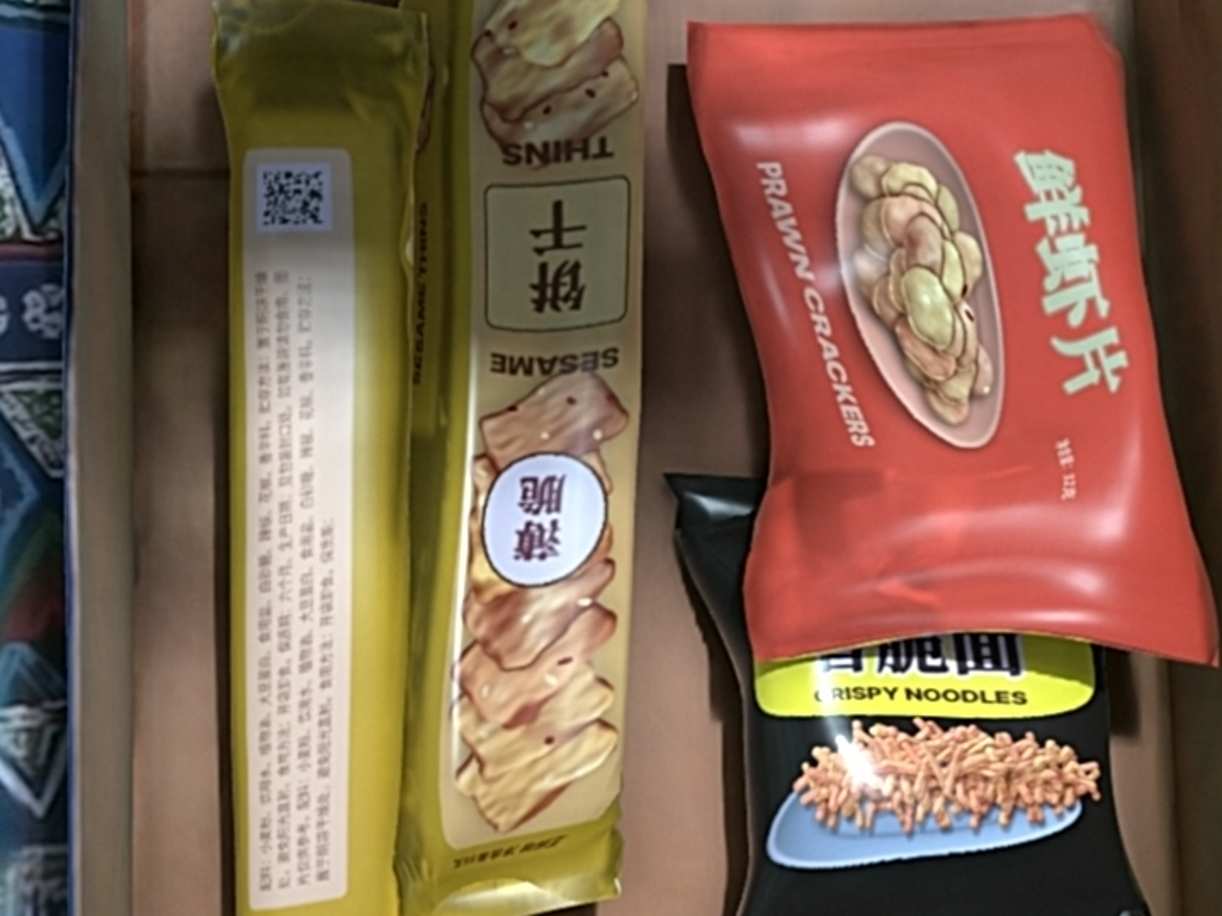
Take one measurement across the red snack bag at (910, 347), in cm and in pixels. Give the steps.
Physical span ≈ 8.1 cm
Opposite edges: (761, 364), (1152, 321)
Span in pixels = √((1152 − 761)² + (364 − 321)²) = 393 px
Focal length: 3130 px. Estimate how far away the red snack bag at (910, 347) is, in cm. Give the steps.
Distance from the camera = focal length × physical span ÷ span in pixels = 3130 × 8.1 ÷ 393 = 64.5 cm
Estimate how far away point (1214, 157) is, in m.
0.644
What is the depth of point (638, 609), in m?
0.675
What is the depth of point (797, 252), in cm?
66.8
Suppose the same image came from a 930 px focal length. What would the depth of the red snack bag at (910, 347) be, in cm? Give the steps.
Distance from the camera = focal length × physical span ÷ span in pixels = 930 × 8.1 ÷ 393 = 19.2 cm
